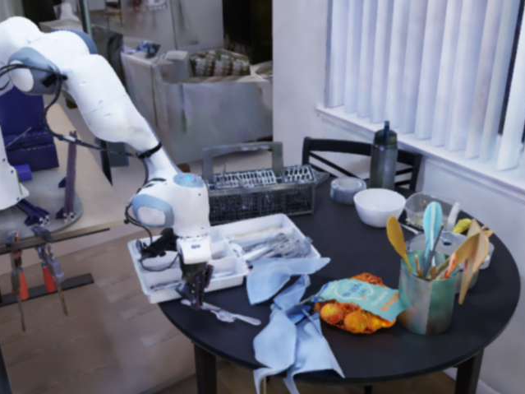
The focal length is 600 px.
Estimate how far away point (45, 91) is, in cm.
128.9
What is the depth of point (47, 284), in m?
1.67
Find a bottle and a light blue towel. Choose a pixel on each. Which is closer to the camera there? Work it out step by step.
Bottle: pixel (388, 158), depth ≈ 198.4 cm
Light blue towel: pixel (310, 343), depth ≈ 139.3 cm
Comparison: 139.3 < 198.4
Answer: light blue towel
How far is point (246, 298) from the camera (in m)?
1.59
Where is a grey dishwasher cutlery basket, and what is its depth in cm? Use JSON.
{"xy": [282, 174], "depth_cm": 197.2}
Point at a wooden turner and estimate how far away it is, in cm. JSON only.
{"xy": [466, 252], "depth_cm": 139.4}
